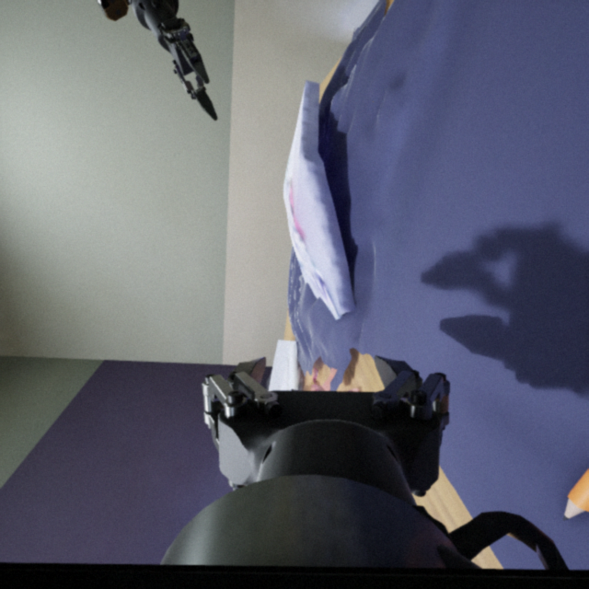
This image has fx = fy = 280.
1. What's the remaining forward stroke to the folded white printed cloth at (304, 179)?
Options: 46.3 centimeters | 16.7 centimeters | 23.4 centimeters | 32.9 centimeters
16.7 centimeters
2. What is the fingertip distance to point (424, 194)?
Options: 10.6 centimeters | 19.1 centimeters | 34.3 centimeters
19.1 centimeters
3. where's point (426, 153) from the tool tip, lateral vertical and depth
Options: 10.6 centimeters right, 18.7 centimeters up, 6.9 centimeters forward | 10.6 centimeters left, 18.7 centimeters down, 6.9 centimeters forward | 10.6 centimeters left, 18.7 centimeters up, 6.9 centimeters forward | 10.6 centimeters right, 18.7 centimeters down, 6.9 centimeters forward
10.6 centimeters right, 18.7 centimeters up, 6.9 centimeters forward
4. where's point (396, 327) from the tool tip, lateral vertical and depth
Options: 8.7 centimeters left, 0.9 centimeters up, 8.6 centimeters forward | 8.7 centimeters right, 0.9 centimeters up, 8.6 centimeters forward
8.7 centimeters right, 0.9 centimeters up, 8.6 centimeters forward
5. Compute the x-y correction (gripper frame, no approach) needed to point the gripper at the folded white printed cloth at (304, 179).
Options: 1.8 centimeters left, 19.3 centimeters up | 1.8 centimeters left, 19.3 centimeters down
1.8 centimeters left, 19.3 centimeters up
